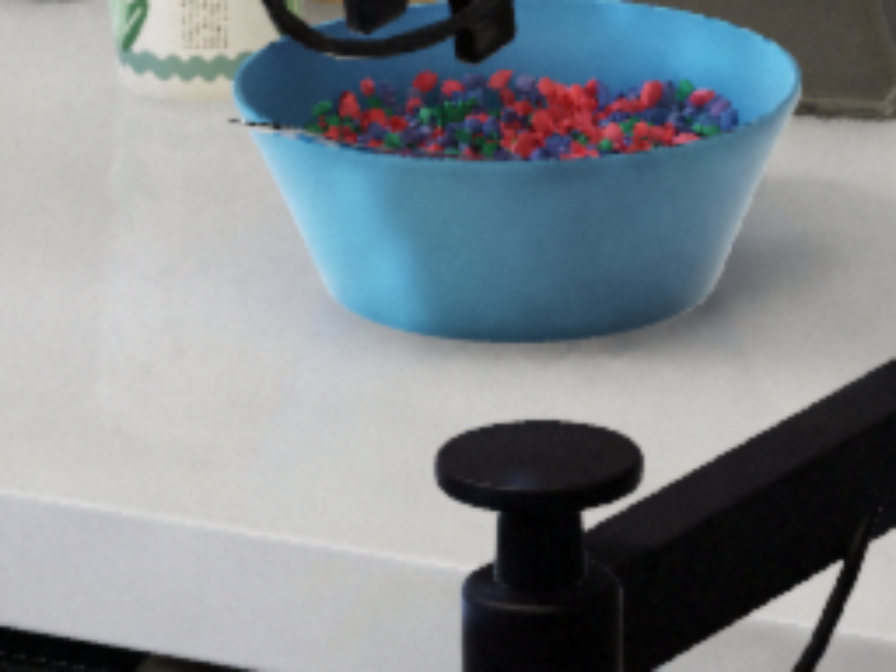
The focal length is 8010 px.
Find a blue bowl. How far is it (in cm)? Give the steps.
Position in the image: (383, 208)
Endpoints: (270, 169), (766, 169)
Span in the image = 766 - 270 = 496 px
Actual span: about 14.9 cm
Depth = focal length * actual span / span in the image = 8010 * 14.9 / 496 = 240.6 cm
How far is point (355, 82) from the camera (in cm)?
250.8
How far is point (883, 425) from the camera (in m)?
1.775
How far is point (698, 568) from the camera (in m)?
1.719
